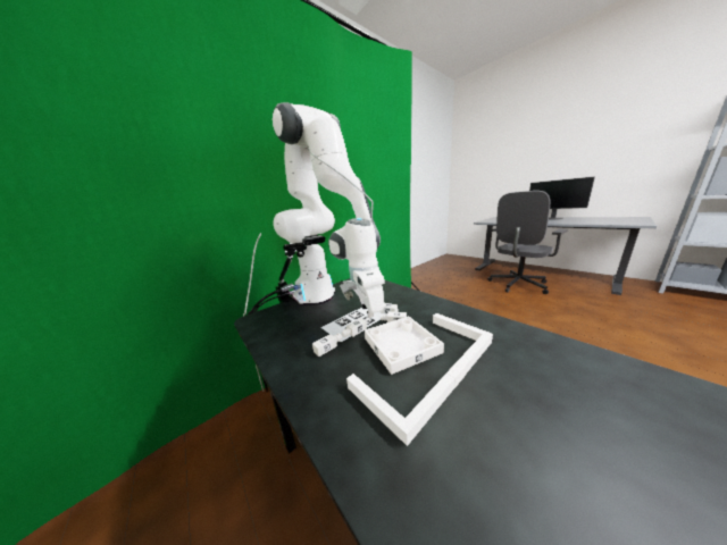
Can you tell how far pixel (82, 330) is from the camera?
About 85.2 cm.
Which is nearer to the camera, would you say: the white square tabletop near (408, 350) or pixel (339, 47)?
The white square tabletop near (408, 350).
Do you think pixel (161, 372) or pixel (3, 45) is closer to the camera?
Pixel (3, 45).
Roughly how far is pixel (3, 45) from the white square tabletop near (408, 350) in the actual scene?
About 152.1 cm.
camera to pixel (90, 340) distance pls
About 87.0 cm.
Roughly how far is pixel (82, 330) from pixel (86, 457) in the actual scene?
About 56.3 cm.
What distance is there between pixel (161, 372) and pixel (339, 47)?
About 211.2 cm.
